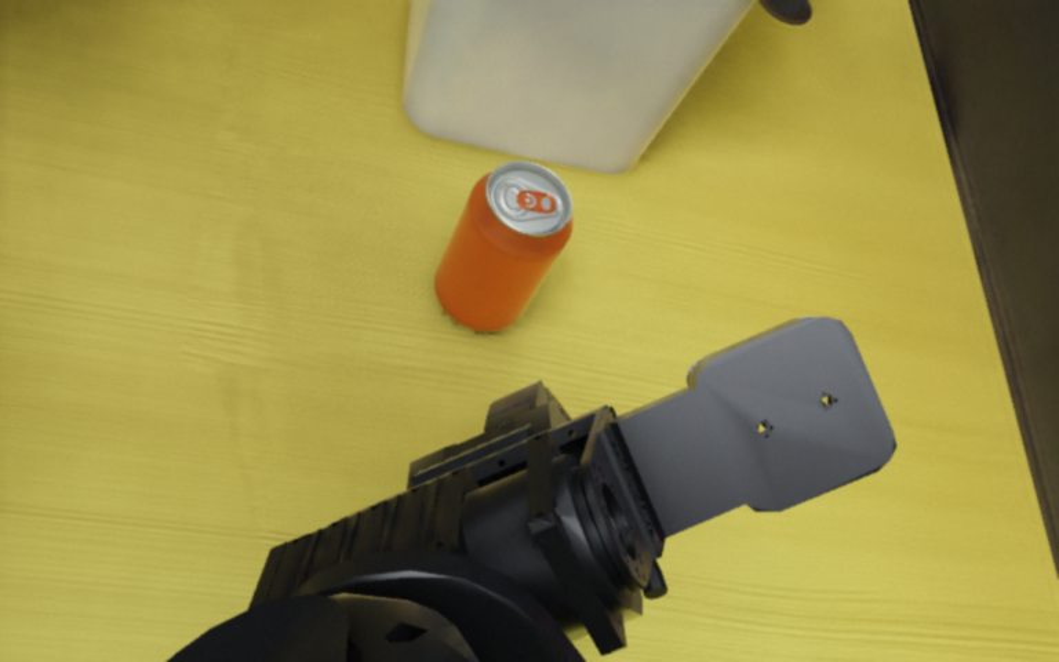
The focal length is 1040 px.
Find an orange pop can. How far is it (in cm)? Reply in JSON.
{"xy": [499, 239], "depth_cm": 61.1}
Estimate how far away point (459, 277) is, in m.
0.656
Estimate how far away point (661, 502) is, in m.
0.300
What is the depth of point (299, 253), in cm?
68.5
